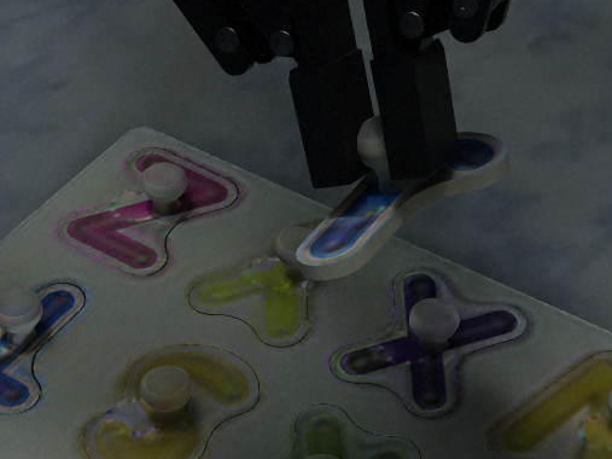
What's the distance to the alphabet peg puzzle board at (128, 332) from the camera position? 49.9cm, roughly.
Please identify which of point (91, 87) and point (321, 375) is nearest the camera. Going with point (321, 375).
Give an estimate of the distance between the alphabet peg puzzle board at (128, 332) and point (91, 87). They're about 10.9cm apart.
